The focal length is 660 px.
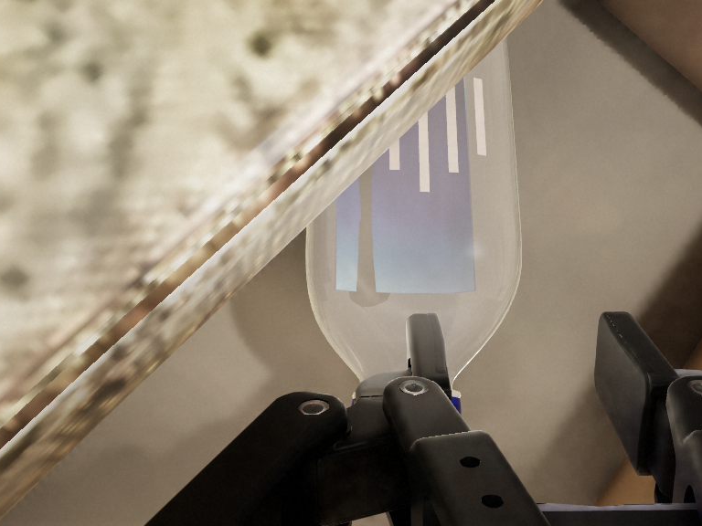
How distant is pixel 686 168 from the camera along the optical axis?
261mm

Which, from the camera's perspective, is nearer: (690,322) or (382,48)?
(382,48)

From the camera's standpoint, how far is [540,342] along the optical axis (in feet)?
0.754

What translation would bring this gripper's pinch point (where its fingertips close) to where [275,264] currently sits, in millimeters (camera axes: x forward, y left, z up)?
(57, 67, 21)

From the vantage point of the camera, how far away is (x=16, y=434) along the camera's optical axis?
8.2 centimetres

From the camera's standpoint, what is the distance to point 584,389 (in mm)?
227

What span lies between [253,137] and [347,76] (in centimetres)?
1.8

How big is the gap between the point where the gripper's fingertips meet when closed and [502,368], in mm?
60

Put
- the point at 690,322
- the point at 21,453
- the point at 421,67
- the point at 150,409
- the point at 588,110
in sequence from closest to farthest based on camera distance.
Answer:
the point at 21,453
the point at 421,67
the point at 150,409
the point at 690,322
the point at 588,110

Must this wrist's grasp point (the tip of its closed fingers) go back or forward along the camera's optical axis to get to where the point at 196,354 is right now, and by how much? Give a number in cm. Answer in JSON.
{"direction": "forward", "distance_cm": 4.5}

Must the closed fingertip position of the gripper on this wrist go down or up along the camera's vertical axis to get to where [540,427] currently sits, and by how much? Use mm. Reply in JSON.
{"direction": "down", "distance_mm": 34}

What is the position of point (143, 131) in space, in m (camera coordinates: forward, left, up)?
(0.091, 0.028, 0.018)

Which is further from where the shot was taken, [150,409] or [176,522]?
[150,409]

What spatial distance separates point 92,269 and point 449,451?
2.14 inches

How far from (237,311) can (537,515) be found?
0.150 meters

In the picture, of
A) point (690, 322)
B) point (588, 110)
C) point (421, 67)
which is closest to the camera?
point (421, 67)

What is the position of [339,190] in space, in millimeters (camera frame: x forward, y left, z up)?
(121, 2, 13)

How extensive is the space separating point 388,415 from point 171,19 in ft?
0.240

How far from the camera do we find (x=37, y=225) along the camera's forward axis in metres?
0.086

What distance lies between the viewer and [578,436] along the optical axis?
0.222m

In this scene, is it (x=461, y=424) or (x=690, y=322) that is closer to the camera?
(x=461, y=424)

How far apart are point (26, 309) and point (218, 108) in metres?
0.036

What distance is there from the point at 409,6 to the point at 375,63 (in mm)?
12

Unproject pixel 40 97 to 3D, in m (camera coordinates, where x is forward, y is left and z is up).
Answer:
(0.091, 0.041, 0.022)

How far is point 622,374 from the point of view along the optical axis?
14.2 cm

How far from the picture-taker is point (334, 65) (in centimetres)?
9.9

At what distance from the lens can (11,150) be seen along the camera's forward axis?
0.088 metres
